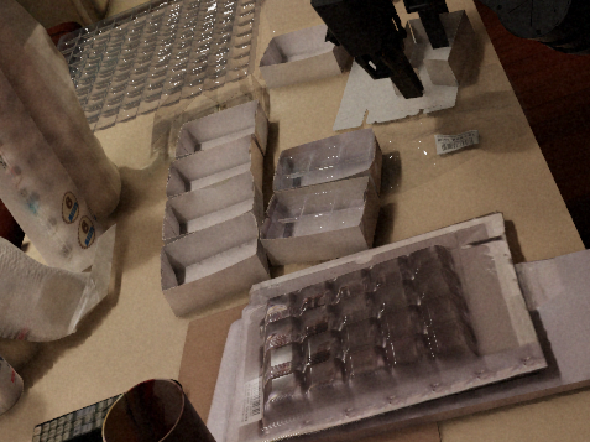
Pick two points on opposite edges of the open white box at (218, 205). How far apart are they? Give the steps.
Physical size ≈ 13.0 cm
Edges: (164, 214), (263, 199)
Apparent size = √((263 − 164)² + (214 − 199)²) = 100 px
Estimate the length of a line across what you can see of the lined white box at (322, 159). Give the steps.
Physical size ≈ 13.2 cm
Edges: (278, 158), (382, 162)
Apparent size = √((382 − 278)² + (162 − 158)²) = 104 px
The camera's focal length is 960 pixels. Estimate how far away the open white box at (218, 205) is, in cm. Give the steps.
Distance = focal length × physical size / apparent size = 960 × 13.0 / 100 = 124.8 cm
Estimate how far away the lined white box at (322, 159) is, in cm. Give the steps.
Distance = focal length × physical size / apparent size = 960 × 13.2 / 104 = 121.8 cm
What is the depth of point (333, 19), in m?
1.038
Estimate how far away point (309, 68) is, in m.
1.391
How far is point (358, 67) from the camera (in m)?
1.374
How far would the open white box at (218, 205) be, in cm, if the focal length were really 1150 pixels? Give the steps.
Distance = focal length × physical size / apparent size = 1150 × 13.0 / 100 = 149.5 cm
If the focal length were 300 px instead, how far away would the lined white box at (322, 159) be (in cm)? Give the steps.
Distance = focal length × physical size / apparent size = 300 × 13.2 / 104 = 38.1 cm
